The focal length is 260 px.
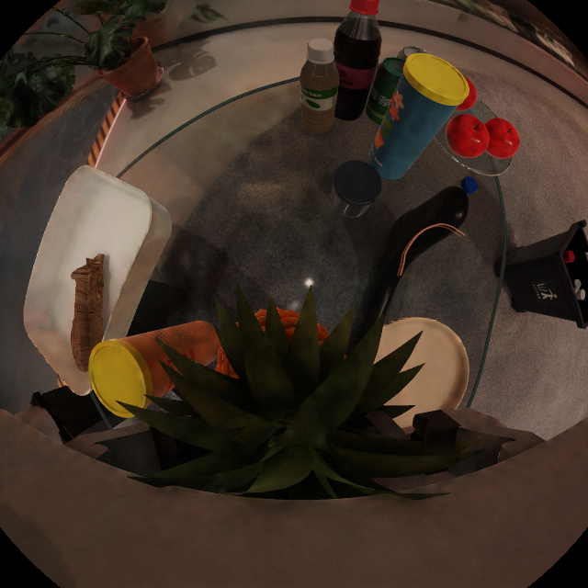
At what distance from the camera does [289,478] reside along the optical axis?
41 mm

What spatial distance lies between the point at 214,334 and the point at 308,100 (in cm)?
34.6

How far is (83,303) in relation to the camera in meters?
0.328

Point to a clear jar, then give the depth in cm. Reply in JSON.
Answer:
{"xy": [349, 191], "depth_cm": 28.7}

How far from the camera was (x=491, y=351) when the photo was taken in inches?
27.83

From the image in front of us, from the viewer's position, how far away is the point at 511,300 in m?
0.704

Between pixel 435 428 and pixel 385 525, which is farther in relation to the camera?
pixel 435 428

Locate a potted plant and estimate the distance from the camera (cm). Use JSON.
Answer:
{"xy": [137, 63], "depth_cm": 60.7}

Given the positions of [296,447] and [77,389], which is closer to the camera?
[296,447]

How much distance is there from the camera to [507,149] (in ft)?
0.925

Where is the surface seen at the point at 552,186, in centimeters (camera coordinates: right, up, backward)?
(119.8, 50.0, -68.8)

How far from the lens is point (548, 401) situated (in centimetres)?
68.1

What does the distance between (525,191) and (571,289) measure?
580mm

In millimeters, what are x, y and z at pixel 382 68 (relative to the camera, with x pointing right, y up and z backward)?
(119, 303, -239)

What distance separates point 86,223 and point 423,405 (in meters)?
0.683

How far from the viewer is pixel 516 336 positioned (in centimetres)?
70.0

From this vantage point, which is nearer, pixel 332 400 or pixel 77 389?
pixel 332 400

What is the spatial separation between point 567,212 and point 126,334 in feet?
5.464

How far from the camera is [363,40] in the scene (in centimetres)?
18.5
